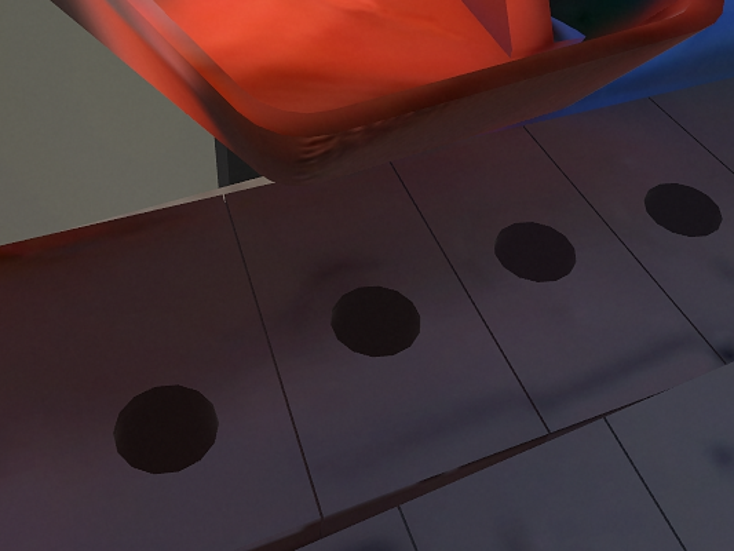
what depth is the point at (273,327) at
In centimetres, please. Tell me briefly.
17.2 cm from the camera.
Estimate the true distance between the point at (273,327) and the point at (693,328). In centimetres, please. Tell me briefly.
About 8.9 cm apart.
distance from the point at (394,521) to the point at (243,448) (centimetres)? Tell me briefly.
Roughly 3.1 cm.
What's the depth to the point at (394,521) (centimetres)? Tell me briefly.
Depth: 14.1 cm.
